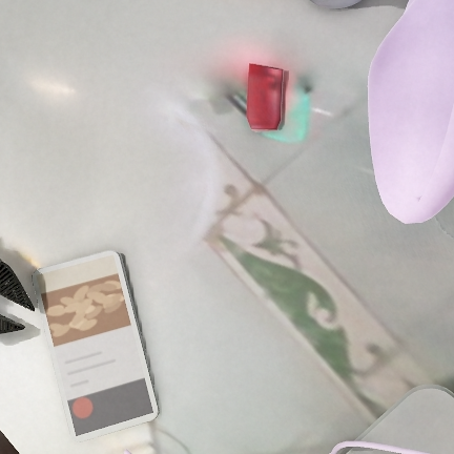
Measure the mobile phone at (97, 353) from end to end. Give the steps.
Actual span ≈ 16.3 cm
Edge pixels: (74, 258), (116, 430)
Span in the image = √((116 − 74)² + (430 − 258)²) = 177 px
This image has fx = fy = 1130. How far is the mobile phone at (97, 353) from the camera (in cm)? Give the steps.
Depth = focal length × actual span / span in the image = 1130 × 16.3 / 177 = 104.1 cm
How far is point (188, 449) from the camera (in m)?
1.02
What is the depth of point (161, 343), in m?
1.04
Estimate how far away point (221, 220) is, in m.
1.06
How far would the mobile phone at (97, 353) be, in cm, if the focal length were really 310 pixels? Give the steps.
Depth = focal length × actual span / span in the image = 310 × 16.3 / 177 = 28.5 cm
